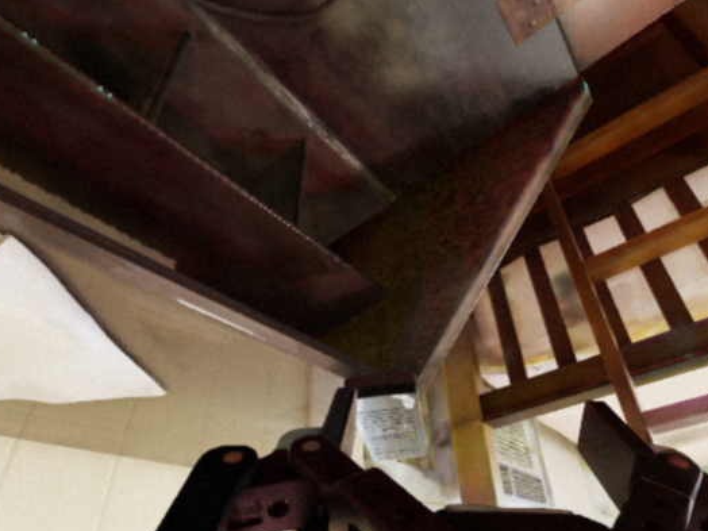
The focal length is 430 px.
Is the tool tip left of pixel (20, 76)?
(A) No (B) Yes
A
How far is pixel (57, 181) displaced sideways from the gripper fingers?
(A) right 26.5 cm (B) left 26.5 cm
B
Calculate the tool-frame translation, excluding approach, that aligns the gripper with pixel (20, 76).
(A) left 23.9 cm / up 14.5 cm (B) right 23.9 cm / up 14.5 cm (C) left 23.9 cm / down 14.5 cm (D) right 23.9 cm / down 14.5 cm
A
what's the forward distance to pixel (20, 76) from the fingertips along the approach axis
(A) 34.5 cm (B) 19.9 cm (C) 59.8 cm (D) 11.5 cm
D
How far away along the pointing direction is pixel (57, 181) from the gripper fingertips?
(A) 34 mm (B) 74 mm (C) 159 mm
C
